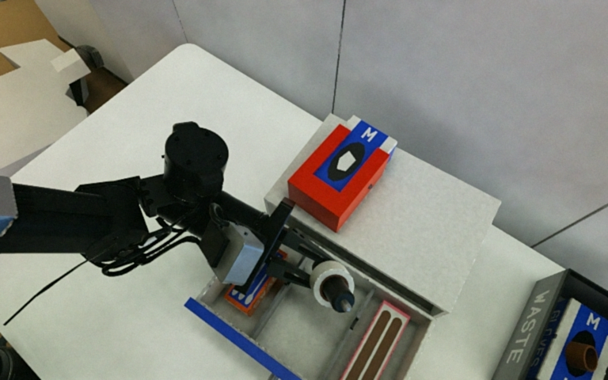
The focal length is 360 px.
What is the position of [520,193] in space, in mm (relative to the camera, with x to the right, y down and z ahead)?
(311, 5, 524)

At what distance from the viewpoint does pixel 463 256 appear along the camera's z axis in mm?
438

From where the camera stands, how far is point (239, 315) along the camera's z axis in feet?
1.541

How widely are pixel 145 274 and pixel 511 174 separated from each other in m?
0.565

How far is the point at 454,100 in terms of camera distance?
477 mm

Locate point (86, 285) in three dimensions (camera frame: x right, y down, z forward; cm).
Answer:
(-33.8, 14.9, 56.8)

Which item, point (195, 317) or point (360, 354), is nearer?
point (360, 354)

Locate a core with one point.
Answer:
[587, 355]

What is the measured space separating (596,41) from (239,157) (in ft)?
1.707

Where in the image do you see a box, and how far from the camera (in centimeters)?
(343, 166), 44.0 centimeters

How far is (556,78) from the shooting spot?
1.231 feet

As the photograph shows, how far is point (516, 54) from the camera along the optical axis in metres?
0.383

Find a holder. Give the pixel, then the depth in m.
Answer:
(333,203), 0.413 m

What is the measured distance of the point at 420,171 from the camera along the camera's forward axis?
49.1 cm

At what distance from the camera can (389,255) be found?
0.439 meters

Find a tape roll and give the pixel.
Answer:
[336,269]

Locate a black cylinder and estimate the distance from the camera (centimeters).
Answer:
(346, 302), 34.7 centimeters

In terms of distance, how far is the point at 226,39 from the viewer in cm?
71.4

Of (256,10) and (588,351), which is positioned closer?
(588,351)

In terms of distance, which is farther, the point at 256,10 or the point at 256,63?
the point at 256,63

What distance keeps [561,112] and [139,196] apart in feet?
1.511

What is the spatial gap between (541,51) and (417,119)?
0.197 m
